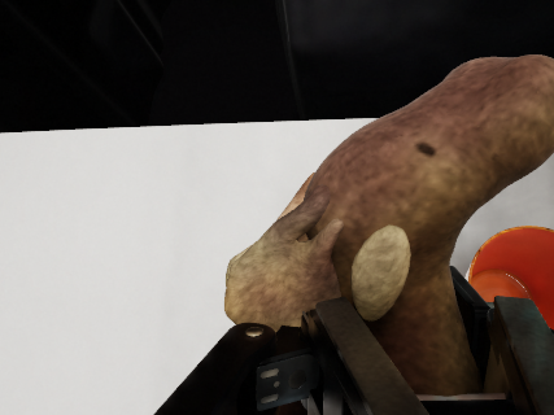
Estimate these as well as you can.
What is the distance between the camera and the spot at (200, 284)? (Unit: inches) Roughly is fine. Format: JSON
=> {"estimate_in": 15}
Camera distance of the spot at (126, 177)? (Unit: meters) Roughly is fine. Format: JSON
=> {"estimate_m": 0.42}
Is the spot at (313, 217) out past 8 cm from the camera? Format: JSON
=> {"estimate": true}
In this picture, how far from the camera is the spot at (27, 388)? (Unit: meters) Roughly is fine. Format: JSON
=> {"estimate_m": 0.37}
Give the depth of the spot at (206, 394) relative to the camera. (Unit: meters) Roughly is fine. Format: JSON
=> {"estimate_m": 0.09}
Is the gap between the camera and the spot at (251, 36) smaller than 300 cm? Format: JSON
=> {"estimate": true}
